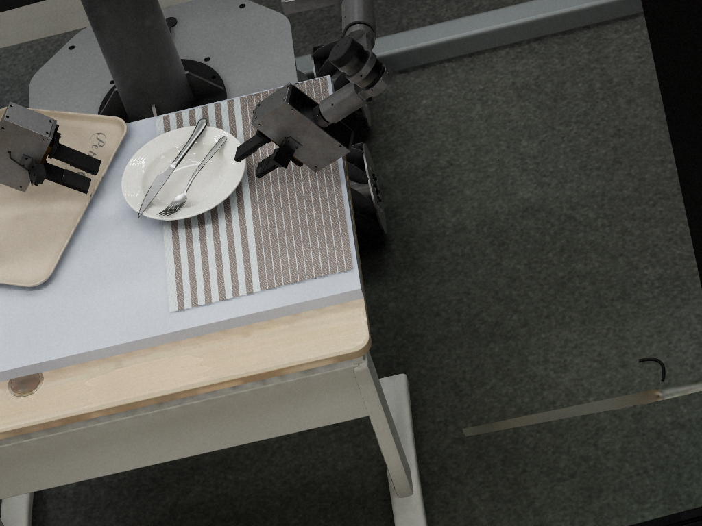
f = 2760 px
(1) Is the silver fork at (179, 201) farther from the camera than pixel (382, 103)? True or false?
Solution: false
(2) Is pixel (178, 191) farther from the camera than pixel (646, 158)? True or false?
Solution: false
(3) Is pixel (502, 186) farther from the camera than the silver steak knife at (202, 125)? True or false?
Solution: true
(4) How far is the silver steak knife at (202, 125) from the silver fork at (179, 201)?
Solution: 0.5 ft
(5) Depth estimate for pixel (312, 509), please.
Solution: 16.0 ft
